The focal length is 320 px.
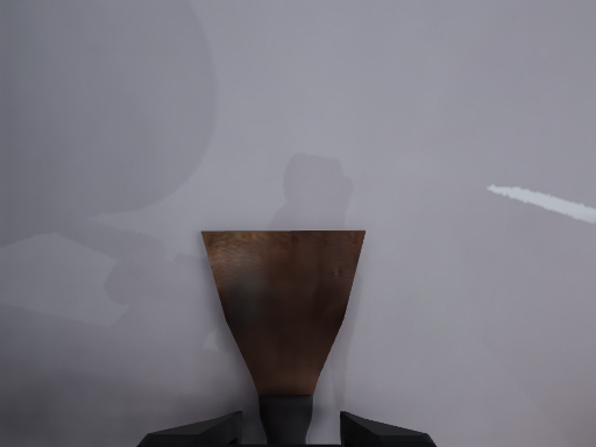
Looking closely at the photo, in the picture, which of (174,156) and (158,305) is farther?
(158,305)

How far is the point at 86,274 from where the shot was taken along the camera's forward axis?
15.2 cm

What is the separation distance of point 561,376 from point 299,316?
148 mm

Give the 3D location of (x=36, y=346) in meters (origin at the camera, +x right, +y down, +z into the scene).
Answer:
(-0.136, 0.064, 0.164)

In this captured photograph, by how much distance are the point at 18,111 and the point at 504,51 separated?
0.20m

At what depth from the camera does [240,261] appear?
0.15 metres

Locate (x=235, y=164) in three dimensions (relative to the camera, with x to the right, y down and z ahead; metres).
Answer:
(-0.027, -0.026, 0.138)

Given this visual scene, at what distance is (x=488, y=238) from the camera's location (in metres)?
0.15

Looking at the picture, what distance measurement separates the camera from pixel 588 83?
13.0 centimetres

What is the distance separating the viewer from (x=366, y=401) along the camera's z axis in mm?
175

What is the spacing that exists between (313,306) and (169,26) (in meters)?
0.13

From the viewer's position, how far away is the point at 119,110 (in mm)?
131

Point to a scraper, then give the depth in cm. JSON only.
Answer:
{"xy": [275, 290], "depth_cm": 15.2}

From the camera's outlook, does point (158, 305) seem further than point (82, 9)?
Yes

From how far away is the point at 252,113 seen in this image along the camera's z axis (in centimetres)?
13.2

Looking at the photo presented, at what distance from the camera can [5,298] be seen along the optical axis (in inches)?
6.14

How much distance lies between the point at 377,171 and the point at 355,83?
0.124ft

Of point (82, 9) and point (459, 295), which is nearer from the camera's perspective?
point (82, 9)
